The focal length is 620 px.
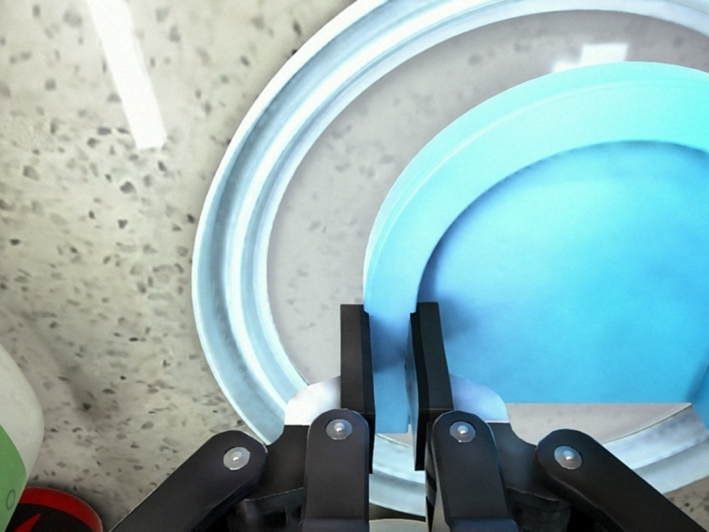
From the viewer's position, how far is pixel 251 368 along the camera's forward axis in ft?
0.63

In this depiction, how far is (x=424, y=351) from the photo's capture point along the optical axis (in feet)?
0.47

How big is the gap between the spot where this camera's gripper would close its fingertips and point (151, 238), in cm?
7.1

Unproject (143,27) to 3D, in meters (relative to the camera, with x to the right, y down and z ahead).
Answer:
(-0.048, -0.055, 0.141)

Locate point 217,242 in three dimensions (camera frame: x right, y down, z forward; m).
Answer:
(-0.037, -0.006, 0.166)

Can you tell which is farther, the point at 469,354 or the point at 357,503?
the point at 469,354

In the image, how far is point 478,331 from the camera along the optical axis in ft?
0.56

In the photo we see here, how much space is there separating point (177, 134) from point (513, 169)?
0.08m

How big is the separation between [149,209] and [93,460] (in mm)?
113

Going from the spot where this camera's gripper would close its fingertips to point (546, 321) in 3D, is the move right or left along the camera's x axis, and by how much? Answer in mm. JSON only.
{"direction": "right", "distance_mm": 44}

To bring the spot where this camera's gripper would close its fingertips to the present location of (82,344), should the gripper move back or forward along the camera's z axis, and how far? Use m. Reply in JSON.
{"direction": "forward", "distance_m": 0.032}

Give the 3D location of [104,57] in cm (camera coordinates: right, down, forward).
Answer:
(-5.9, -4.9, 14.5)

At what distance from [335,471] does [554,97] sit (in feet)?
0.27

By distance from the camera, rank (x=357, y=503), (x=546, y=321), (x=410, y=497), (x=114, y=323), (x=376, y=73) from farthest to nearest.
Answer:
(x=410, y=497), (x=114, y=323), (x=546, y=321), (x=376, y=73), (x=357, y=503)

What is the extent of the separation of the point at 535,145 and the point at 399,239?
0.117 feet

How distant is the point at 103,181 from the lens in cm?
16.3

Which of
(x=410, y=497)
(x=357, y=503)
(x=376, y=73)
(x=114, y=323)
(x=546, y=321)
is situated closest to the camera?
(x=357, y=503)

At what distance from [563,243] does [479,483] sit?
7.0 cm

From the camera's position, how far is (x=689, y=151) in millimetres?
141

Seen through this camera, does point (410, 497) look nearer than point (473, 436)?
No

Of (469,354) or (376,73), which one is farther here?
(469,354)

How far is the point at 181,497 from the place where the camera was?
0.11m

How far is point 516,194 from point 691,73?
0.04 metres

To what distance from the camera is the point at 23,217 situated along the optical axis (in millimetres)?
170

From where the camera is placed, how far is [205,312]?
0.558ft

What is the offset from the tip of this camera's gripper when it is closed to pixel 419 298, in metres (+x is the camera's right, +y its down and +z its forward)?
(0.008, -0.009, 0.001)

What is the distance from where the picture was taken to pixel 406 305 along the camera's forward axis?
0.15 m
